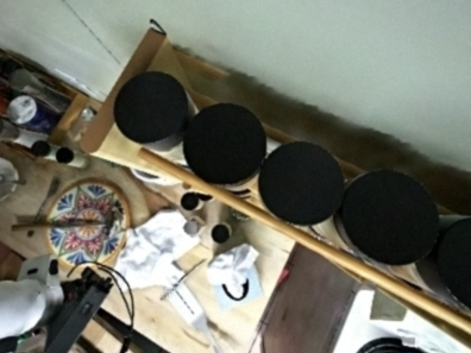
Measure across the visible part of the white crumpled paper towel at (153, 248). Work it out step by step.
Actual span ≈ 20.1 cm
Edges: (137, 227), (178, 281)
Span in the image = √((178 − 137)² + (281 − 227)²) = 68 px
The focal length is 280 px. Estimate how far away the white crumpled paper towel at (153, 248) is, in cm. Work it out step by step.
Depth = focal length × actual span ÷ span in the image = 280 × 20.1 ÷ 68 = 82.8 cm
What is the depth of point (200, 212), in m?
0.871
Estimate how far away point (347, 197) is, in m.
0.150
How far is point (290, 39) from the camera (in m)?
0.132
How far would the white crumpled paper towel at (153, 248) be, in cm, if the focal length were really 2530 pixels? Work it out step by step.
Depth = focal length × actual span ÷ span in the image = 2530 × 20.1 ÷ 68 = 747.8 cm
